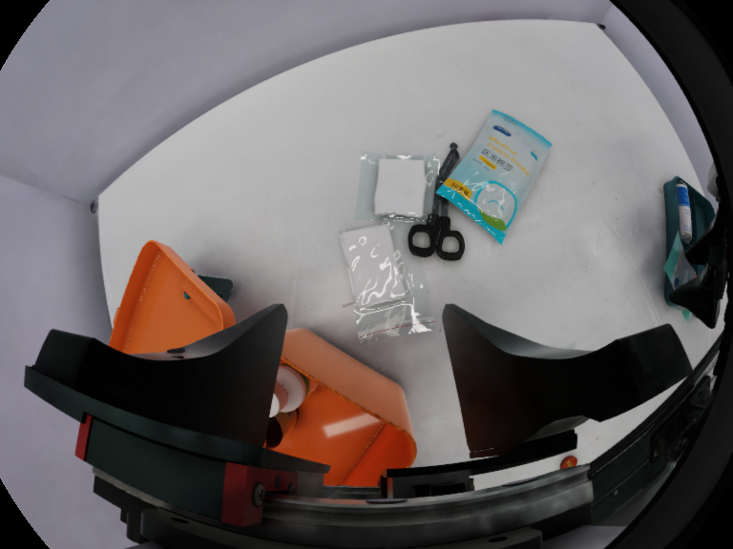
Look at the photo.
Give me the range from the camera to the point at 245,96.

roughly 35.2 centimetres

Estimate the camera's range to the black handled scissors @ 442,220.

roughly 30.2 centimetres

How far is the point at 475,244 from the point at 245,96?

roughly 38.6 centimetres

